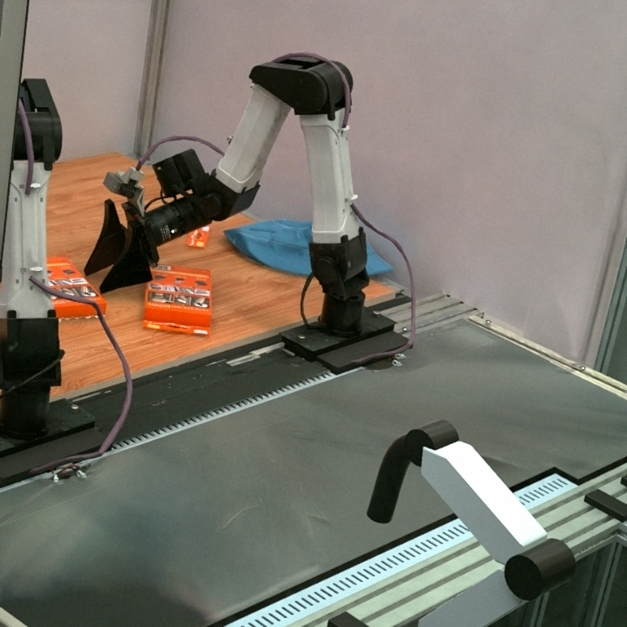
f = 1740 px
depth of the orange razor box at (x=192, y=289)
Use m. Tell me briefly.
Roughly 2.71 m from the viewpoint.
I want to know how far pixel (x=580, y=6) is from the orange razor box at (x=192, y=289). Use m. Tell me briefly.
Around 0.73 m, point to point.
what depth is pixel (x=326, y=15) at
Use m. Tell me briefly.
It's roughly 2.97 m from the lens.
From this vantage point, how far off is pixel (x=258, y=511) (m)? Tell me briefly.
Maybe 2.17 m.
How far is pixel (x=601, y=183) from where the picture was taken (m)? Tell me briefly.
I'd say 2.66 m.
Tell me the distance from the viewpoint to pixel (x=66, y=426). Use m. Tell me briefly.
2.24 m or so.
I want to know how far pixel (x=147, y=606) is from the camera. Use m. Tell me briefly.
1.94 m, roughly.
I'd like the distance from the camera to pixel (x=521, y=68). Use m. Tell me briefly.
It's 2.72 m away.
